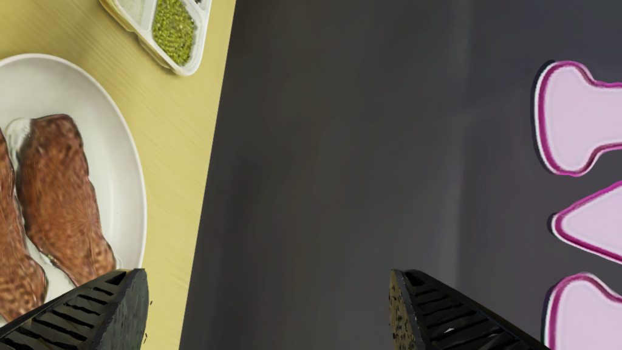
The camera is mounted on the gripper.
Can you tell if the white divided tray seen at column 162, row 58 is more than 30 centimetres away from the camera? Reply YES or NO.

YES

How far does the camera sit from the spot at column 403, row 339?

Roughly 12.6 centimetres

Is the spot at column 48, row 134 less than 39 centimetres away from where the picture was taken? Reply YES or NO.

NO

